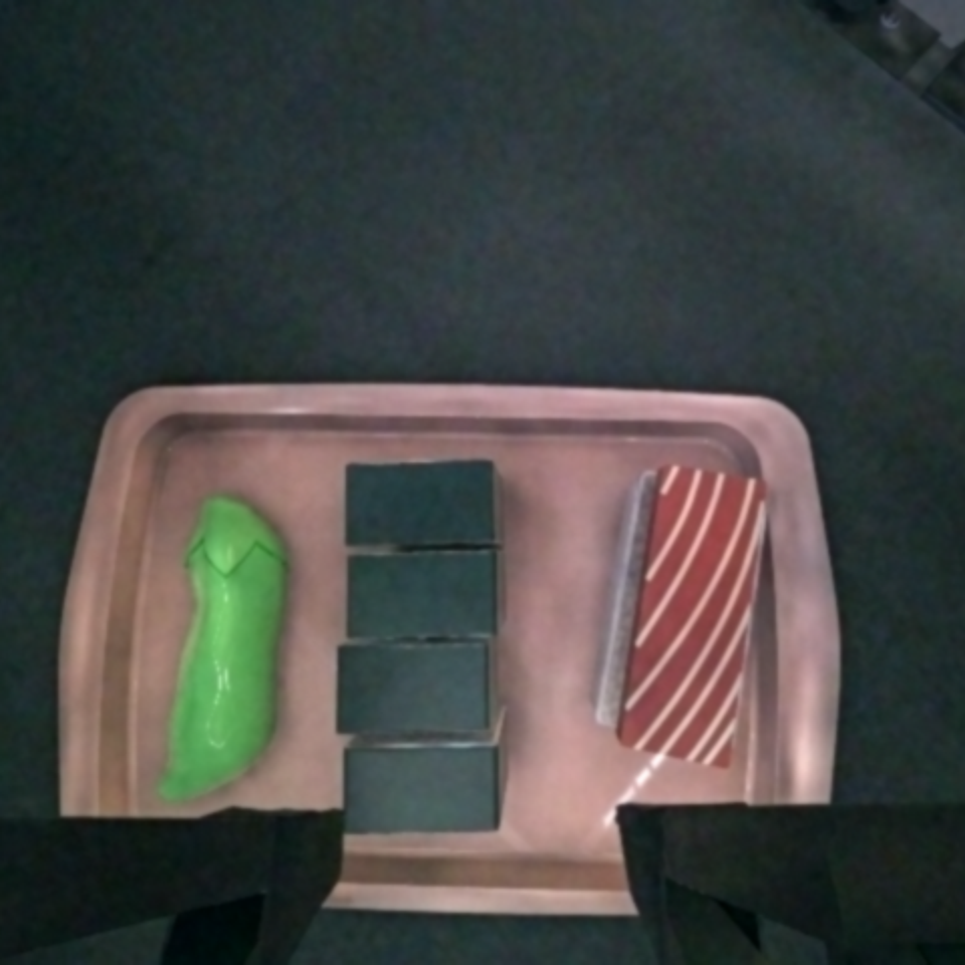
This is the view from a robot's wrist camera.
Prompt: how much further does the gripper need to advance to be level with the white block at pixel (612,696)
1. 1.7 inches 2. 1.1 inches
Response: 1.

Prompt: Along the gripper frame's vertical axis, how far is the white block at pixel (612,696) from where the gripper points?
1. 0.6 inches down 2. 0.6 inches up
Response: 2.

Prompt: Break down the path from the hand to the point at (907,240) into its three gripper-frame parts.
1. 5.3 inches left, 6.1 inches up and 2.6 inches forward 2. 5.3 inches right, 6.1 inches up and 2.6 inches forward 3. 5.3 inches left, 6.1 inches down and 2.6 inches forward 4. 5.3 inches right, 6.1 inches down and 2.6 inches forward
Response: 2.

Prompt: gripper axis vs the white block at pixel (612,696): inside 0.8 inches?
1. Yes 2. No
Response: 2.

